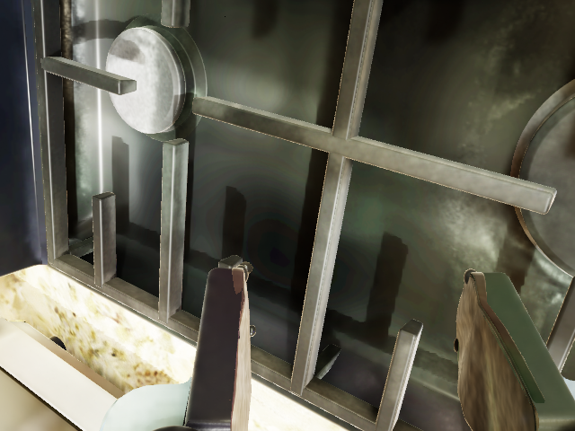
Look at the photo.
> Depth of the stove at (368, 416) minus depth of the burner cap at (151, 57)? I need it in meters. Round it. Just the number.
-0.05
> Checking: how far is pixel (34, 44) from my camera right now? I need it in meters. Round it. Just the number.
0.34
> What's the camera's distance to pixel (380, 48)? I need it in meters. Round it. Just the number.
0.27
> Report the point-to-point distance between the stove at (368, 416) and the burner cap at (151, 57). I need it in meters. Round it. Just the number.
0.23
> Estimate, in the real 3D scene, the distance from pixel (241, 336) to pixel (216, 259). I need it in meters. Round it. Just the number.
0.27
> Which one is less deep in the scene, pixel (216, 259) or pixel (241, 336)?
pixel (241, 336)
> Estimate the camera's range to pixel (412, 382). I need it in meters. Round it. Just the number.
0.30
